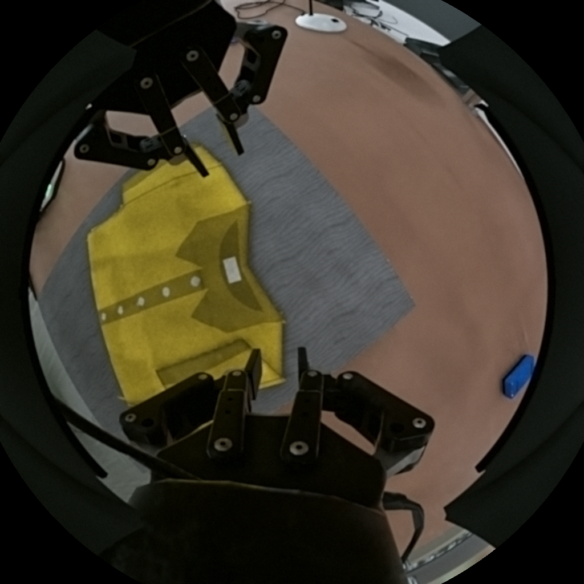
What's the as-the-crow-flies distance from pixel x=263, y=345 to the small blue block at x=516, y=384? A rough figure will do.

Approx. 0.56 m

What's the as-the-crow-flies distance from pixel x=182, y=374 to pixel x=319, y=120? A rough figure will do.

Approx. 0.43 m

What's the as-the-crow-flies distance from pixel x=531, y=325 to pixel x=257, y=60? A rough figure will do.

Approx. 0.70 m

